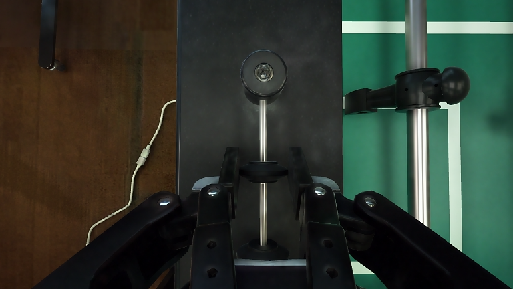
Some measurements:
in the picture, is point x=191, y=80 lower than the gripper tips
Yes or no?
no
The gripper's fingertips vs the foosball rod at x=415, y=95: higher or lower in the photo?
lower
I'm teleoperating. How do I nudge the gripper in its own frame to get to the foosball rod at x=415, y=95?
right: 0.124 metres, then up: 0.018 metres, then forward: 0.068 metres
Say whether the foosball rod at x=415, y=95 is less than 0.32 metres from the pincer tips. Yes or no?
yes
